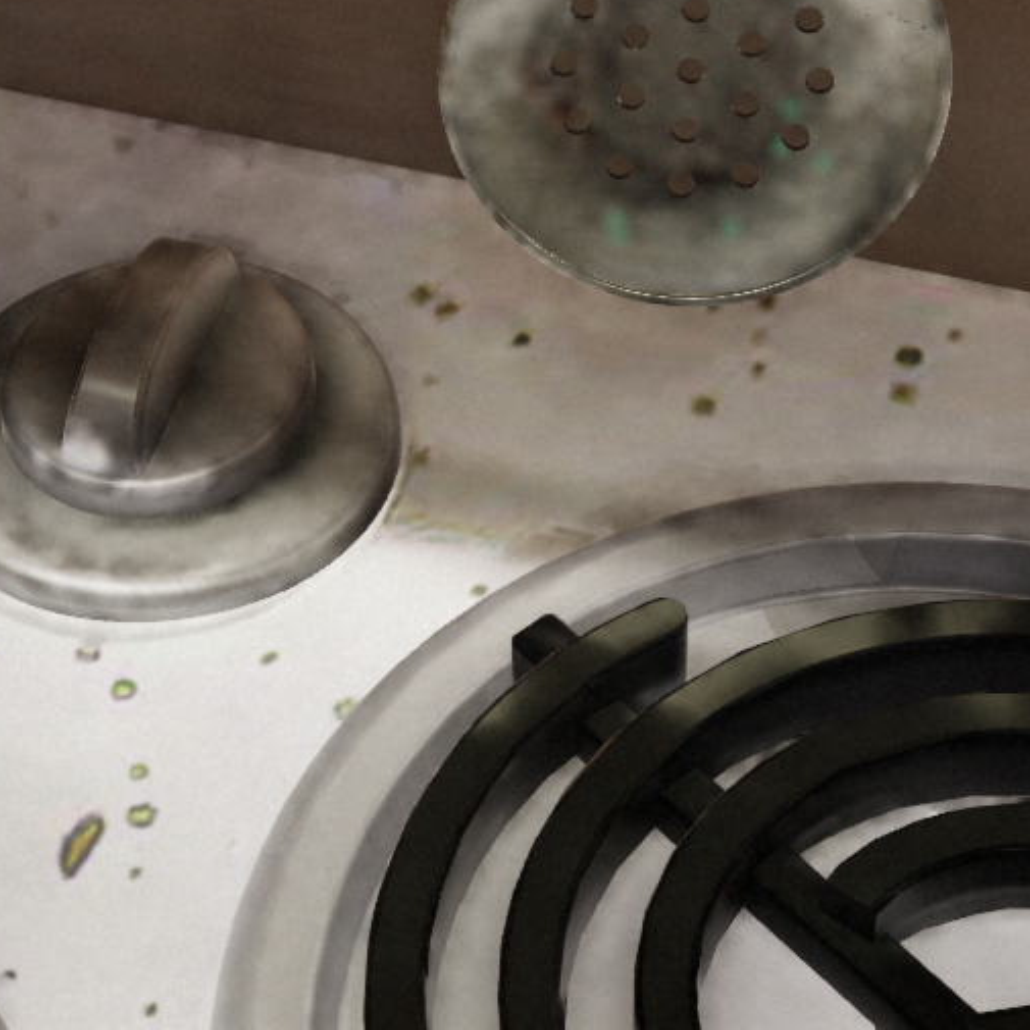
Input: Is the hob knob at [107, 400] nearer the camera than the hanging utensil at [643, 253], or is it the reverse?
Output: The hanging utensil.
